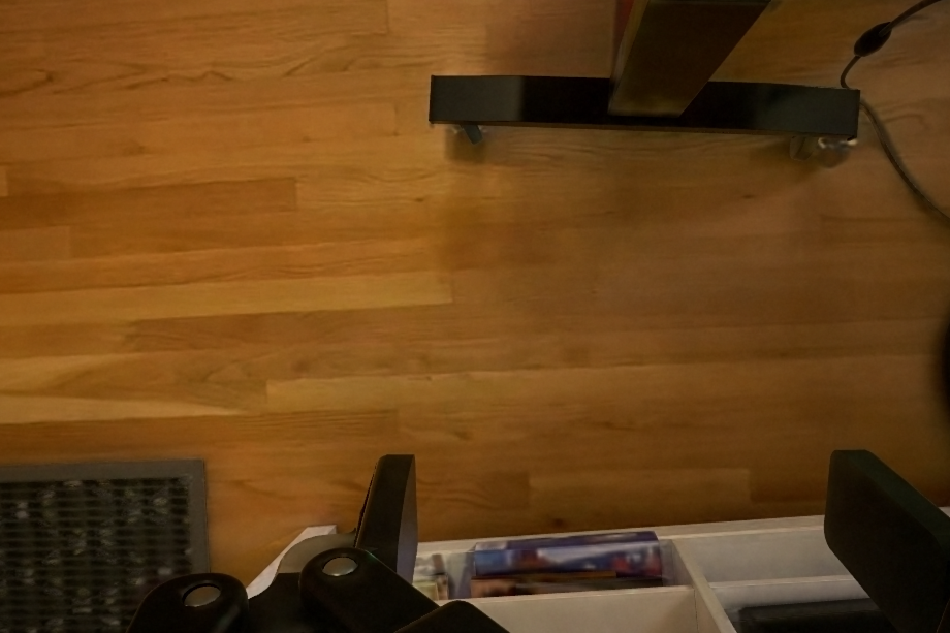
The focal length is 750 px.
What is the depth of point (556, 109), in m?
1.093
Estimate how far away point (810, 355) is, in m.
1.199
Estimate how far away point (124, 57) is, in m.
1.303
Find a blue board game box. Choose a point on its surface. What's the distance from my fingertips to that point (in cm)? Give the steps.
Where the fingertips would meet: at (611, 463), depth: about 16.7 cm
Blue board game box: at (596, 537), depth: about 106.1 cm
Ahead = object depth - fingertip depth = 106.1 - 16.7 = 89.4 cm
Right of the fingertips: about 14.3 cm
Down from the fingertips: about 29.7 cm
Distance = sqrt(ahead^2 + right^2 + down^2) = sqrt(89.4^2 + 14.3^2 + 29.7^2) = 95.3 cm
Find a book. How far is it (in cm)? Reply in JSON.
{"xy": [494, 587], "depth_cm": 102.5}
